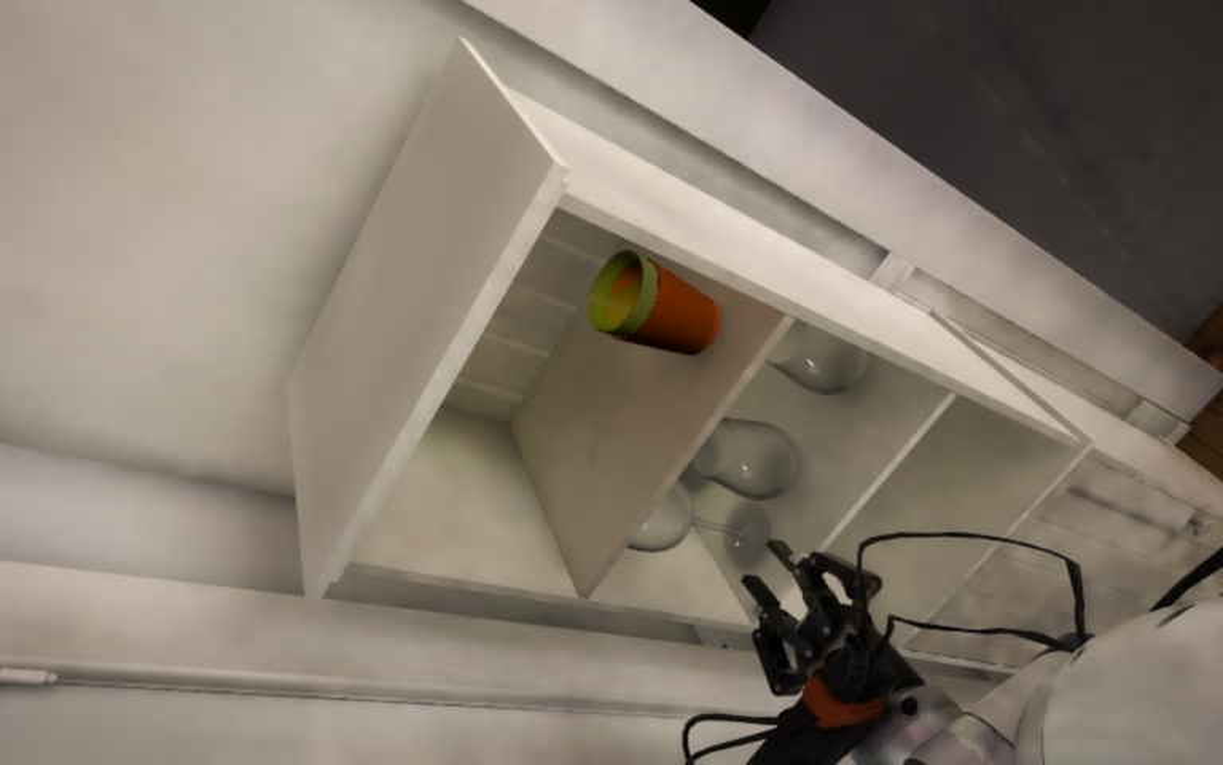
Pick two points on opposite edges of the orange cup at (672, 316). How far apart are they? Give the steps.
True size ≈ 6.4 cm
Edges: (659, 348), (687, 282)
Size in pixels = √((687 - 659)² + (348 - 282)²) = 72 px
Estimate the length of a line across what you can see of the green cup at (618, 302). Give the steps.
True size ≈ 7.7 cm
Edges: (604, 332), (642, 256)
Size in pixels = √((642 - 604)² + (332 - 256)²) = 85 px
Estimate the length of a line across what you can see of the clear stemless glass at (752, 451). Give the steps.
True size ≈ 8.6 cm
Edges: (732, 490), (767, 423)
Size in pixels = √((767 - 732)² + (490 - 423)²) = 76 px
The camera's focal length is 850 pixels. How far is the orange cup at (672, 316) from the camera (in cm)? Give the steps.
Depth = focal length × true size / size in pixels = 850 × 6.4 / 72 = 75.6 cm
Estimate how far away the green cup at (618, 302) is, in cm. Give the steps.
Depth = focal length × true size / size in pixels = 850 × 7.7 / 85 = 77.0 cm
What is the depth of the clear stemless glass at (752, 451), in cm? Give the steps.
Depth = focal length × true size / size in pixels = 850 × 8.6 / 76 = 96.2 cm
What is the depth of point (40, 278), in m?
0.793
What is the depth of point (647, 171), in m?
0.859
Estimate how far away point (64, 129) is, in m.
0.734
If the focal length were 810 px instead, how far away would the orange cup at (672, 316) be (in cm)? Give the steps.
Depth = focal length × true size / size in pixels = 810 × 6.4 / 72 = 72.0 cm
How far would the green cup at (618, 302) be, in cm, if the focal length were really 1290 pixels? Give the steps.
Depth = focal length × true size / size in pixels = 1290 × 7.7 / 85 = 116.9 cm
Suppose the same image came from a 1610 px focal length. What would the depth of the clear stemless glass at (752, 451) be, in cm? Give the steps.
Depth = focal length × true size / size in pixels = 1610 × 8.6 / 76 = 182.2 cm
